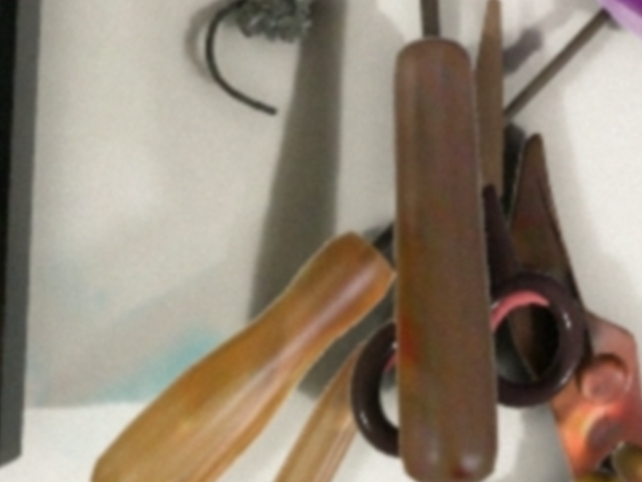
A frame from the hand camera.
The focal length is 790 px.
Input: How far away does the wooden-handled screwdriver at (306, 477) sit from the point where this was shot (centimetres)?
Output: 22.5 centimeters
Input: Pixel (474, 317) is how far from the wooden-handled screwdriver at (306, 477) (centimetres)?
Output: 6.9 centimeters
Input: In the actual world, pixel (450, 105) is how far from pixel (581, 378) (centimetres)?
Output: 8.9 centimeters
Input: Find which of pixel (520, 103) and pixel (458, 413) lies farther from the camera.
Output: Pixel (520, 103)
